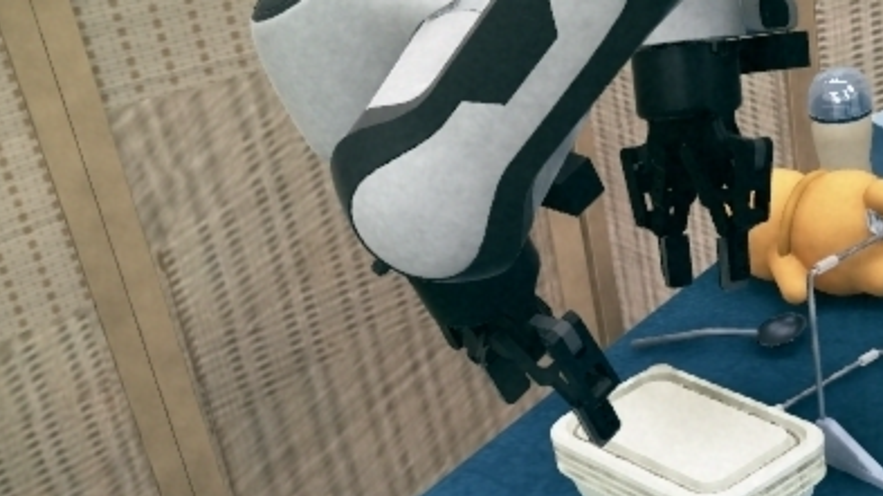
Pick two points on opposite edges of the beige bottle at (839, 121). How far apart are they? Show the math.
Physical size ≈ 5.4 cm
Endpoints: (813, 121), (871, 121)
Size in pixels = 871 − 813 = 58 px
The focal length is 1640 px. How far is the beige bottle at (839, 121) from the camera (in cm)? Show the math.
Depth = focal length × physical size ÷ size in pixels = 1640 × 5.4 ÷ 58 = 152.7 cm
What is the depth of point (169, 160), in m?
1.427
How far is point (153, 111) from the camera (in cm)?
140.4
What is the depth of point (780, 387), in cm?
132.0
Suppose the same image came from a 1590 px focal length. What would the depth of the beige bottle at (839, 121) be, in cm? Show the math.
Depth = focal length × physical size ÷ size in pixels = 1590 × 5.4 ÷ 58 = 148.0 cm
